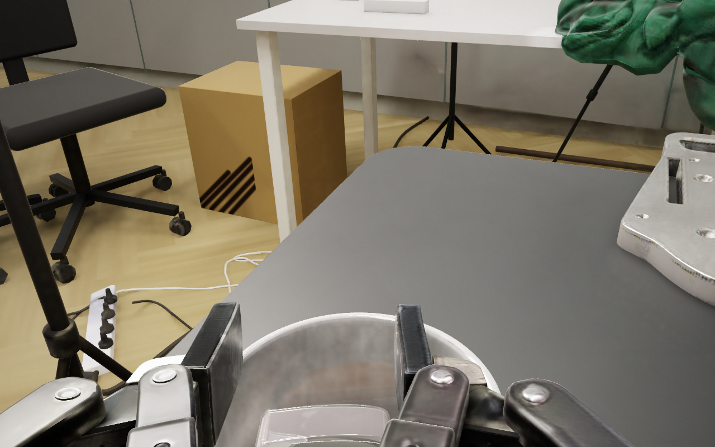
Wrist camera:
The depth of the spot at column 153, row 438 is 4 inches.
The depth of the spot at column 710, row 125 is 44 inches.
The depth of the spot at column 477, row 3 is 61 inches.
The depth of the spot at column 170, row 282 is 71 inches.
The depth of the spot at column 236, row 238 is 79 inches.
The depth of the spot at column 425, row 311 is 16 inches.
